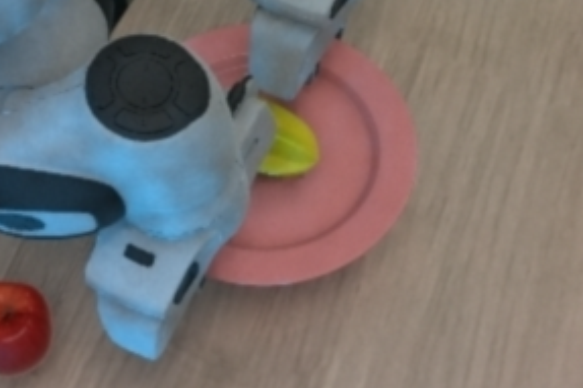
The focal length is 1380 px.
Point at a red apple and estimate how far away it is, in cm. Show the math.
Pixel: (9, 313)
Opposite edges: (4, 280), (4, 375)
Span in pixels = 375 - 280 = 95 px
True span ≈ 7.4 cm
Distance = focal length · true span / span in pixels = 1380 · 7.4 / 95 = 107.5 cm
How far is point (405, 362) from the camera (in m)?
1.135
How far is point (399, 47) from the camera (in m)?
1.285
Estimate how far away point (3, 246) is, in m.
1.175
